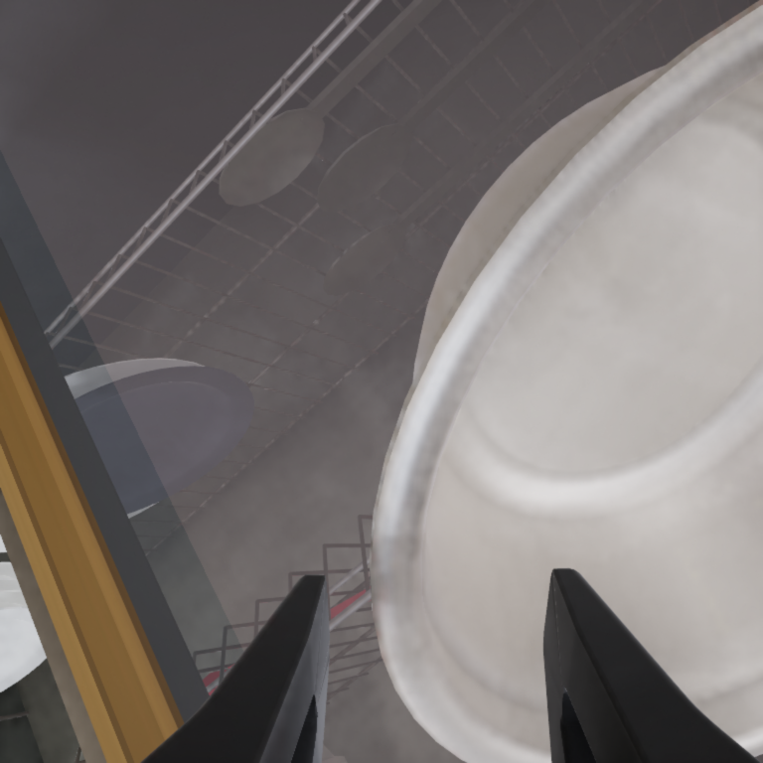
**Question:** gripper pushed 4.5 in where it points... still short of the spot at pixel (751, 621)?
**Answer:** No

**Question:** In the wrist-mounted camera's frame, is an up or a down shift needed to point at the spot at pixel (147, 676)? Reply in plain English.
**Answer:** Down from the camera's view.

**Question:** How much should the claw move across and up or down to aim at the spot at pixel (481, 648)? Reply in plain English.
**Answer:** Needs 0.4 in right and 1.2 in down to point at the spot at pixel (481, 648).

